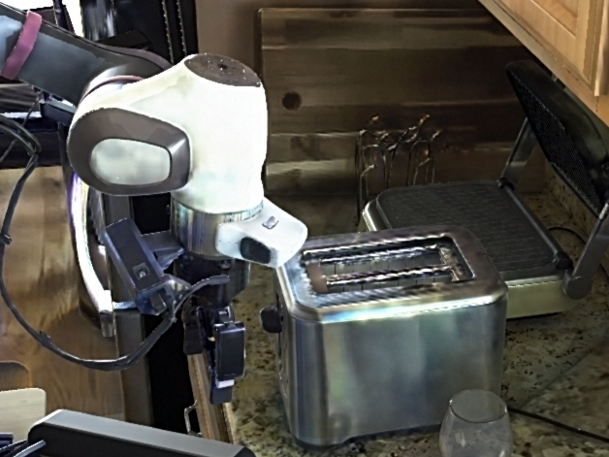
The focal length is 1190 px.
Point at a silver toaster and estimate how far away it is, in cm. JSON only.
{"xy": [349, 301], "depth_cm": 136.0}
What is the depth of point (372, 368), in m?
1.389
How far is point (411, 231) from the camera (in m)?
1.511
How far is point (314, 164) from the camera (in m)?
2.026
